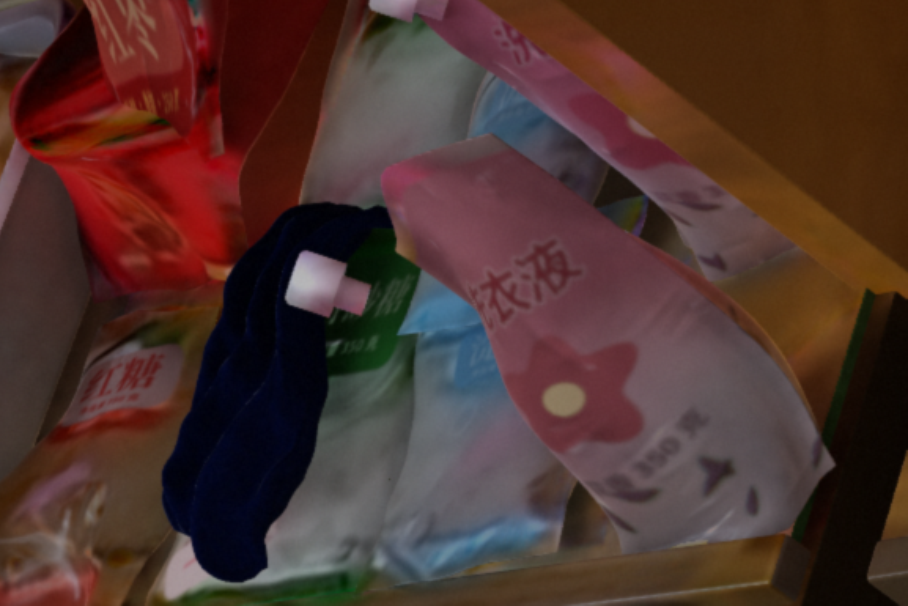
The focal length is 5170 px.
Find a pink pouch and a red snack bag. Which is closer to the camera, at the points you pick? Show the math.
Pink pouch: at (653, 395), depth: about 190.5 cm
Red snack bag: at (200, 229), depth: about 229.5 cm
Comparison: 190.5 < 229.5
Closer to the camera: pink pouch
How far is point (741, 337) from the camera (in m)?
1.895
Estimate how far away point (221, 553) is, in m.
2.141
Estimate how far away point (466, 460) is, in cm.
206.0
